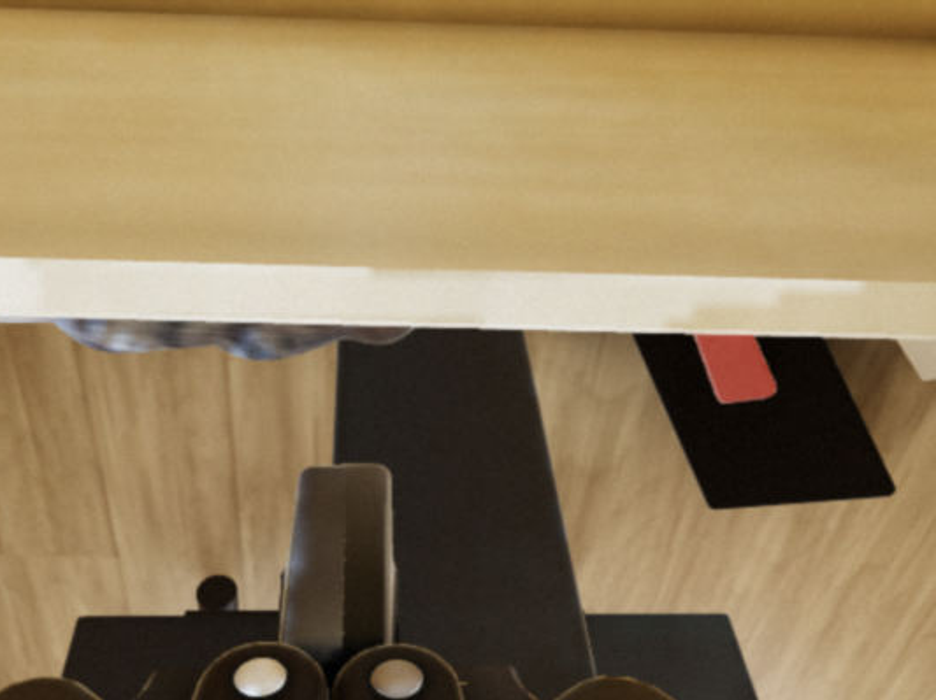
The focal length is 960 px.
gripper line to the surface at x=578, y=135, vertical (wrist cam): 4.0 cm up
the surface at x=401, y=455 or the surface at x=792, y=174 closer to end-of-arm tool: the surface at x=792, y=174
fingers to the surface at x=578, y=135 forward along the tool axis: 7.0 cm
